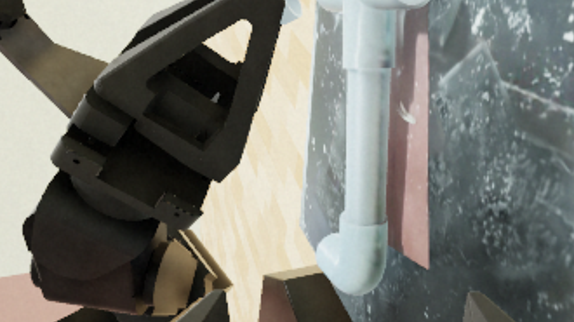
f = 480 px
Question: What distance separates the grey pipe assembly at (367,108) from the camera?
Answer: About 295mm.

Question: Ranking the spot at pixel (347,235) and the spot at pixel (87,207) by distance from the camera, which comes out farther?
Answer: The spot at pixel (347,235).

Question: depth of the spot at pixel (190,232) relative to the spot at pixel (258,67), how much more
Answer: About 391mm.

